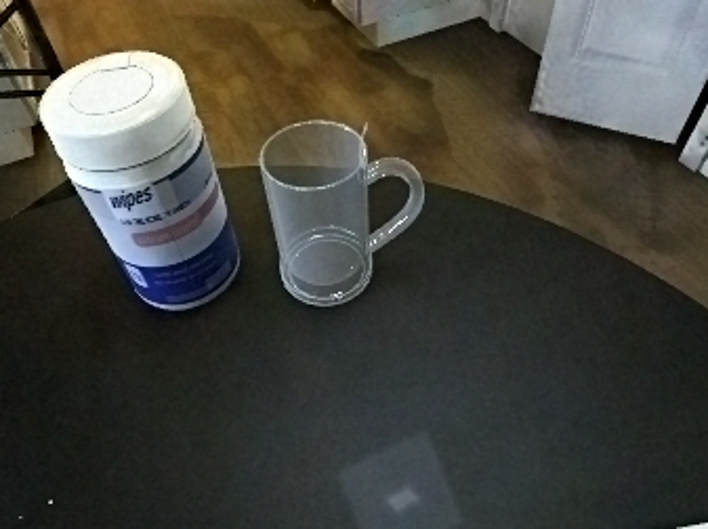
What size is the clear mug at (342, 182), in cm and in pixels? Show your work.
Real size ≈ 15.7 cm
Edge pixels: (331, 121), (363, 287)
Size in the image = √((363 - 331)² + (287 - 121)²) = 169 px
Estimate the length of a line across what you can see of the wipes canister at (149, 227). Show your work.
Real size ≈ 10.4 cm
Edge pixels: (107, 242), (224, 201)
Size in the image = √((224 - 107)² + (242 - 201)²) = 124 px
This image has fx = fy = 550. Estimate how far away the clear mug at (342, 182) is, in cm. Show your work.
Distance from the camera = focal length · real size / size in the image = 550 · 15.7 / 169 = 51.1 cm
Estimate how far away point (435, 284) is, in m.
0.53
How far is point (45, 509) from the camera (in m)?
0.41
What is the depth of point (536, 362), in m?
0.46
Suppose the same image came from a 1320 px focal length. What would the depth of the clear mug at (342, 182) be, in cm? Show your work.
Distance from the camera = focal length · real size / size in the image = 1320 · 15.7 / 169 = 122.6 cm
